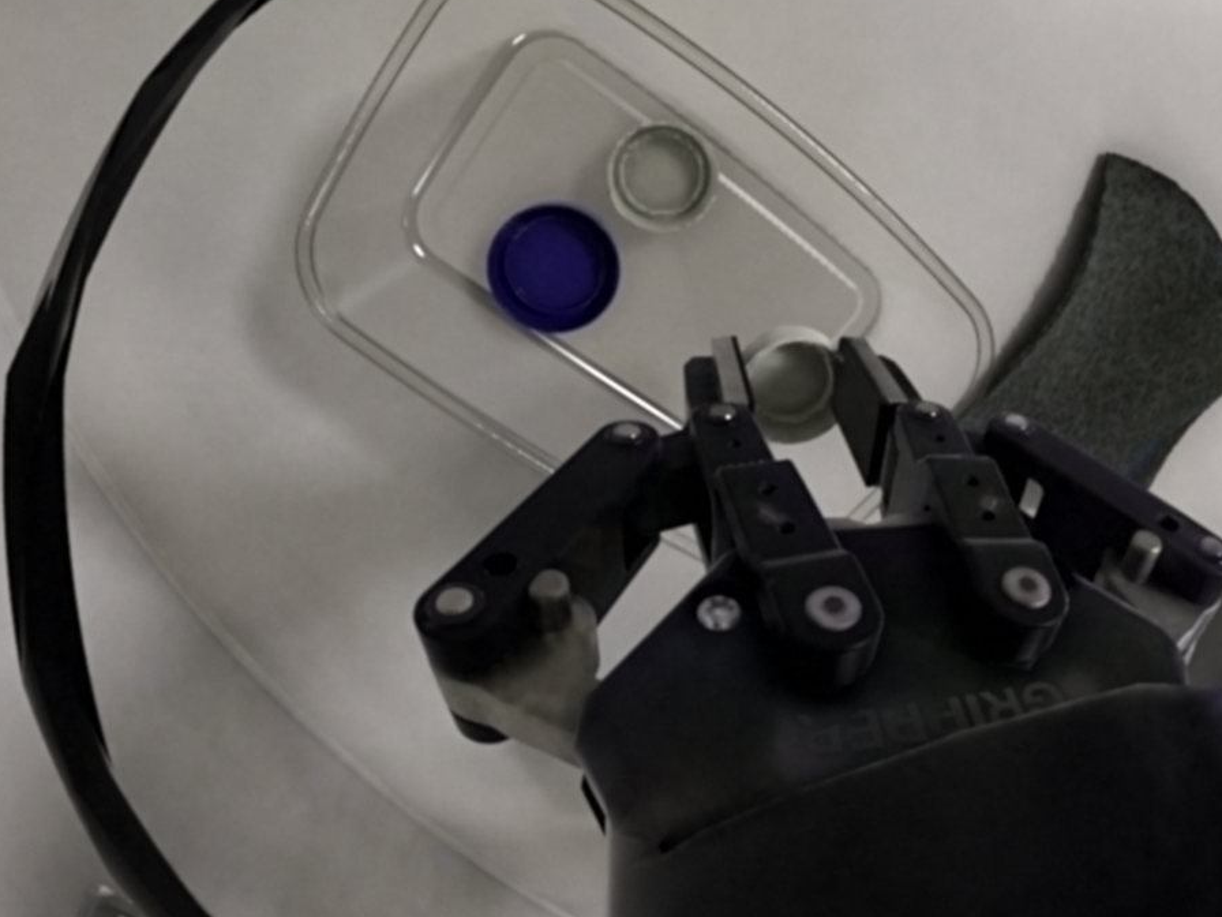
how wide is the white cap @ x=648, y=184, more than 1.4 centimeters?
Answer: yes
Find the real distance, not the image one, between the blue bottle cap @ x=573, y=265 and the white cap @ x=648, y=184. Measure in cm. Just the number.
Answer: 3.5
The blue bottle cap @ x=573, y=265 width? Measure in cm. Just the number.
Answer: 4.2
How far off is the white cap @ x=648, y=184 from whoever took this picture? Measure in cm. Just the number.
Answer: 19.2
